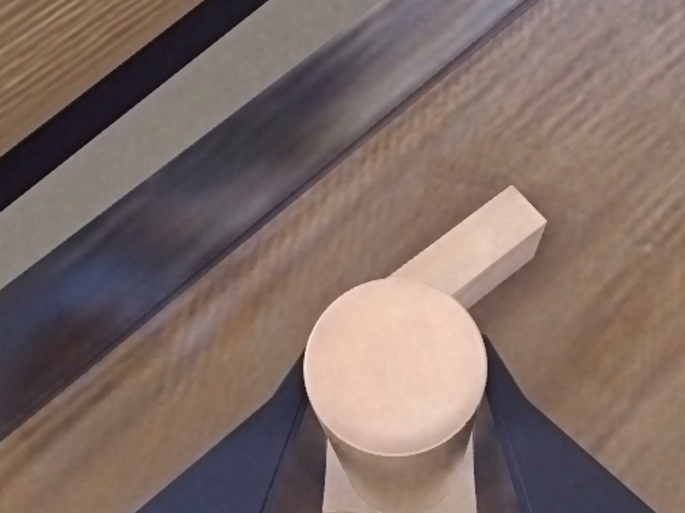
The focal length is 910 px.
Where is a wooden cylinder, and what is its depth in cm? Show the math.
Pixel: (382, 418)
Opposite edges: (325, 431), (485, 352)
Size in the image = sqrt((485 - 325)**2 + (431 - 352)**2) = 178 px
Physical size ~ 2.9 cm
Depth = focal length * physical size / size in the image = 910 * 2.9 / 178 = 14.8 cm
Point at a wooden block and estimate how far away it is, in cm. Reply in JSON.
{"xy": [456, 256], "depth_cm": 25.3}
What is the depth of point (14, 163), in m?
0.155
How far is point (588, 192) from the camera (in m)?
0.294
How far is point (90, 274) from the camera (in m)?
0.277
